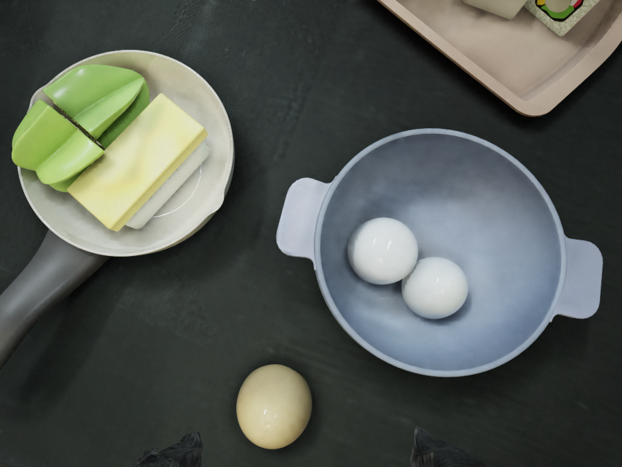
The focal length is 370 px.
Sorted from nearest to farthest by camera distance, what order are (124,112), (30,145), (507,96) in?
(30,145)
(124,112)
(507,96)

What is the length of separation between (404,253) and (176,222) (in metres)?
0.14

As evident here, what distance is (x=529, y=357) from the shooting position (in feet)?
0.73

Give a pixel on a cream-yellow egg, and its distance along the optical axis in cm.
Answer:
(269, 420), 18.3 cm

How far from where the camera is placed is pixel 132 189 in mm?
197

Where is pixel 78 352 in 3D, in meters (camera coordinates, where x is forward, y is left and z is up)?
(0.219, 0.138, -0.070)

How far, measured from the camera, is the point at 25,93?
0.24m

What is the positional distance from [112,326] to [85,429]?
0.193 feet

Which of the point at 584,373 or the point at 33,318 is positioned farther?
the point at 584,373

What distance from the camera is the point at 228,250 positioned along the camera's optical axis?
0.23 metres

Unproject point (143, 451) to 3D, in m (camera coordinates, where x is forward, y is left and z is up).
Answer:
(0.212, 0.096, -0.125)

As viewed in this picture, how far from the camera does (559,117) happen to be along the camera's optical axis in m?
0.24

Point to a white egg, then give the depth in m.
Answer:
[435, 292], 0.194 m

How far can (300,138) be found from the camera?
24.0cm

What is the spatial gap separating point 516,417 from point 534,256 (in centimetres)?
9.9

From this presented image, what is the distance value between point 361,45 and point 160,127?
14.3cm

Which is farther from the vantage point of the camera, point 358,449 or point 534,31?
point 534,31

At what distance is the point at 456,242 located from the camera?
0.23 m

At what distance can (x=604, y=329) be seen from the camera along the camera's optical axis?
226mm
